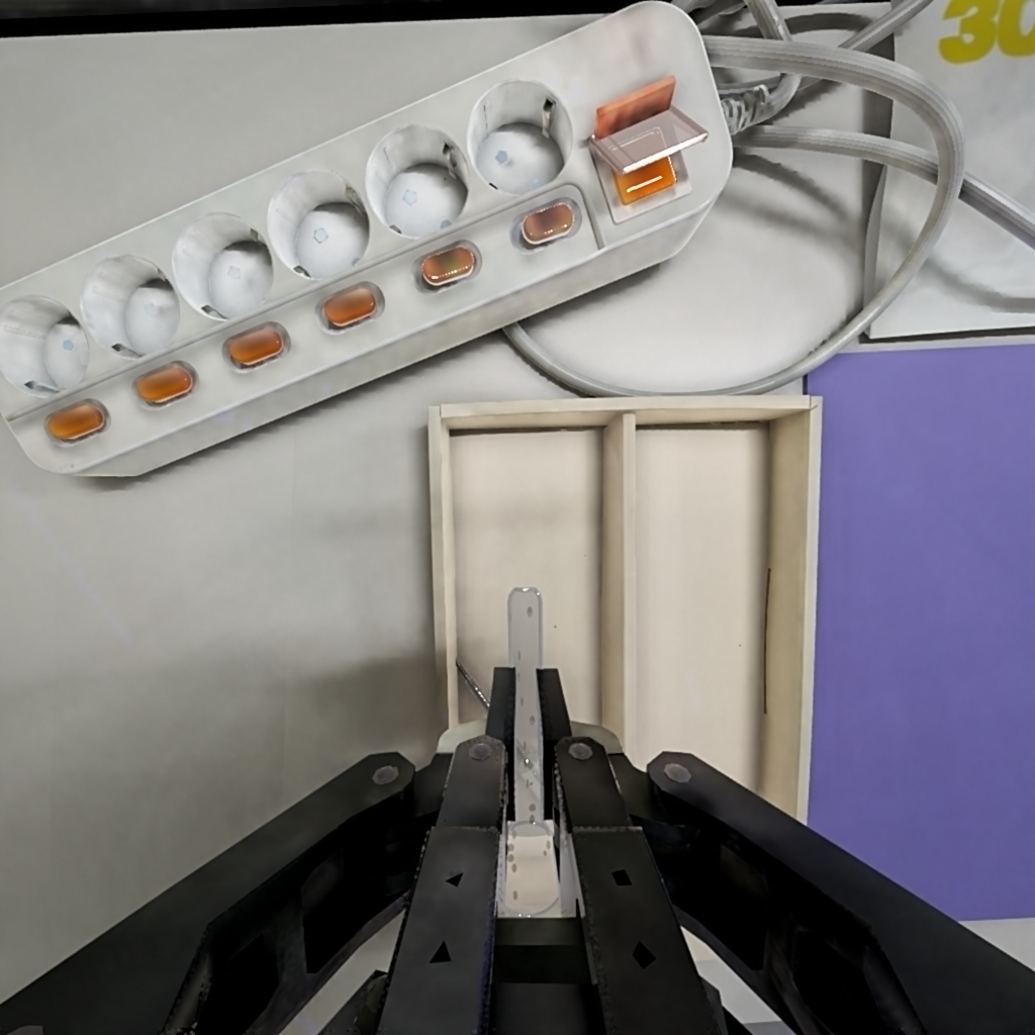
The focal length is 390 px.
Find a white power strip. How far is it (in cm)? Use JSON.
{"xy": [509, 164], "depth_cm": 16.5}
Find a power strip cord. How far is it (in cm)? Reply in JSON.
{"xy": [946, 172], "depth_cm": 15.9}
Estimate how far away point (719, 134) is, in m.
0.148
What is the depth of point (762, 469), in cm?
20.6
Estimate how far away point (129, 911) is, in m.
0.223
